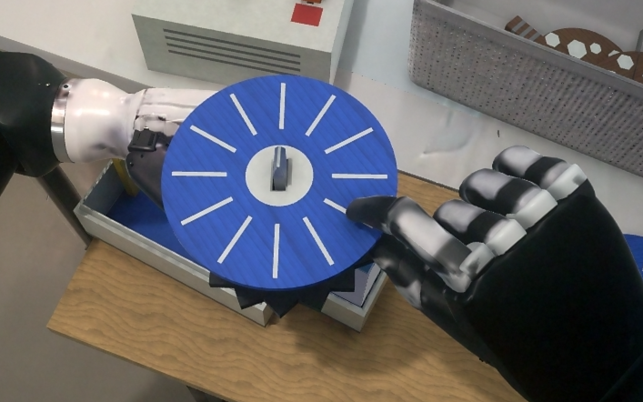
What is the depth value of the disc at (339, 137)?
0.373 m
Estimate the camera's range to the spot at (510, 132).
0.704 m
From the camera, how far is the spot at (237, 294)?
0.398 m
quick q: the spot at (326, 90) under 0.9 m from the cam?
yes
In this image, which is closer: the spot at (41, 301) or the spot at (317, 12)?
the spot at (317, 12)
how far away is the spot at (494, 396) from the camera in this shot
0.602 m
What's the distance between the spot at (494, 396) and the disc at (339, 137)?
0.319 m
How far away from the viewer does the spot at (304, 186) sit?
0.363 m
